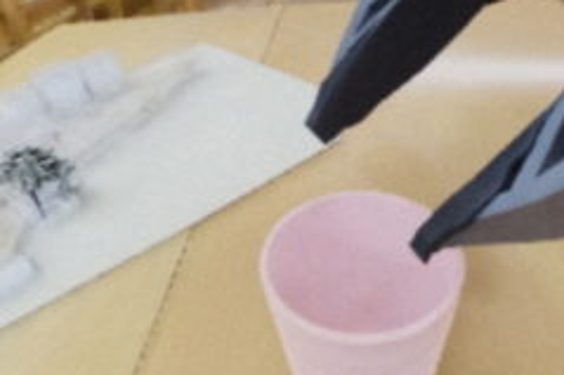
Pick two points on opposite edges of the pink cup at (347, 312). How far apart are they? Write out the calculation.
Physical span ~ 7.1 cm
Edges: (262, 286), (443, 343)
Apparent span = sqrt((443 - 262)**2 + (343 - 286)**2) = 190 px
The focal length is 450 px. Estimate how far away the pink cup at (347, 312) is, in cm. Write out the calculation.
Distance from the camera = focal length * physical span / apparent span = 450 * 7.1 / 190 = 16.8 cm
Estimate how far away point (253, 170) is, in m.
0.408
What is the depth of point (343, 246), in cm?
22.6
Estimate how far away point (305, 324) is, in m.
0.155
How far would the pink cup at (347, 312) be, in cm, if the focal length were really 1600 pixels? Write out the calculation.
Distance from the camera = focal length * physical span / apparent span = 1600 * 7.1 / 190 = 59.8 cm
